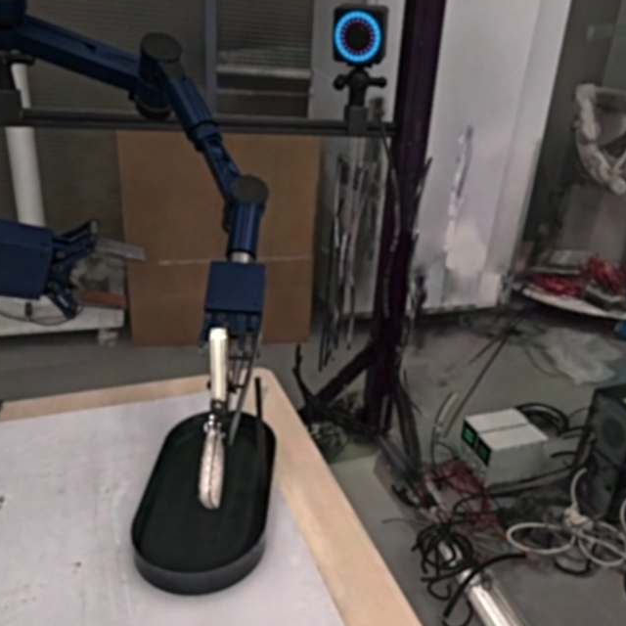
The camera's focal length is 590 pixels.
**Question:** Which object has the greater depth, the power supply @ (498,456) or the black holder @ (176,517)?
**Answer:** The power supply

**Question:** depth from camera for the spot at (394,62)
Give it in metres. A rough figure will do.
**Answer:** 2.0 meters

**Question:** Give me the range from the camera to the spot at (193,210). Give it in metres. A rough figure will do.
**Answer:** 2.2 meters

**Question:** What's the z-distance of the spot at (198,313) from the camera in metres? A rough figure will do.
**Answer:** 2.4 meters

